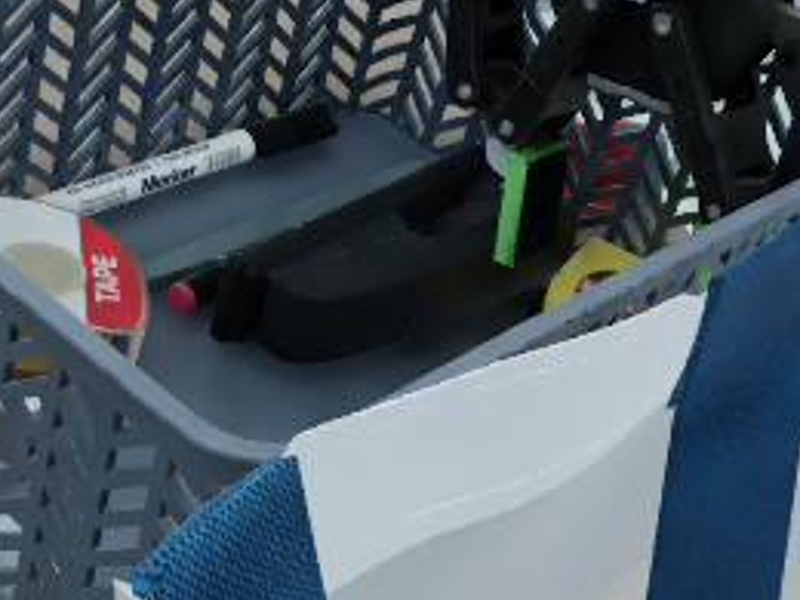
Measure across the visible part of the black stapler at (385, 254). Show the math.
Real span ≈ 4.9 cm
Endpoints: (359, 197), (423, 334)
Span in pixels = √((423 − 359)² + (334 − 197)²) = 151 px
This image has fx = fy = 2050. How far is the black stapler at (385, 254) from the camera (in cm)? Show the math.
Distance = focal length × real span / span in pixels = 2050 × 4.9 / 151 = 66.5 cm
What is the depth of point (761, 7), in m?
0.574
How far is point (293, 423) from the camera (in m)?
0.603
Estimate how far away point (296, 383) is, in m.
0.618
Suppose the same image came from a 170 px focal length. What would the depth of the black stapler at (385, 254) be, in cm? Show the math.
Distance = focal length × real span / span in pixels = 170 × 4.9 / 151 = 5.5 cm
